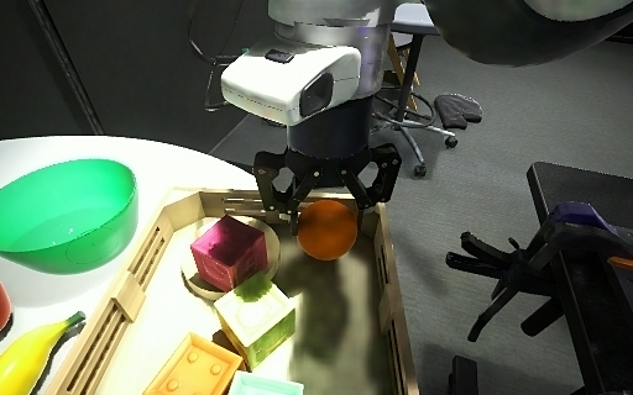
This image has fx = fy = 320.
### camera to the pink block at pixel column 245, row 248 distance pls
30.9 cm

### camera to point column 77, row 57 distance pls
95.4 cm

### The pale yellow block at pixel column 261, row 331 — depth?
26.7 cm

### Compute the norm of the vector from the pale yellow block at pixel column 261, row 331 to point column 129, row 32.
125.1 cm

### Estimate the camera's range to point column 194, row 136.
161.3 cm

### Relative to the camera, is point column 80, row 156 nearer than the wheeled furniture at pixel column 420, row 25? Answer yes or no.
yes

### Tell me the distance from the viewpoint to the yellow banana at pixel column 24, row 379.
25.8 cm

